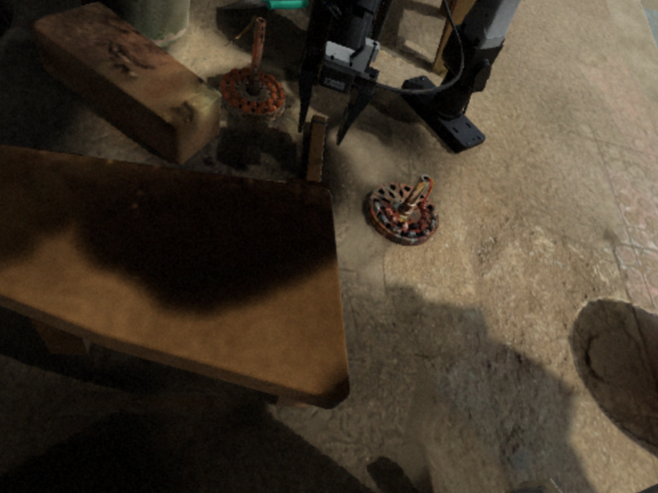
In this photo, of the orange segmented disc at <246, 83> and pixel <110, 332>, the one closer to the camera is pixel <110, 332>.
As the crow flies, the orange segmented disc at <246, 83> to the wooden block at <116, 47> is 22cm.
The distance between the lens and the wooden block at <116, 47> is 68cm.
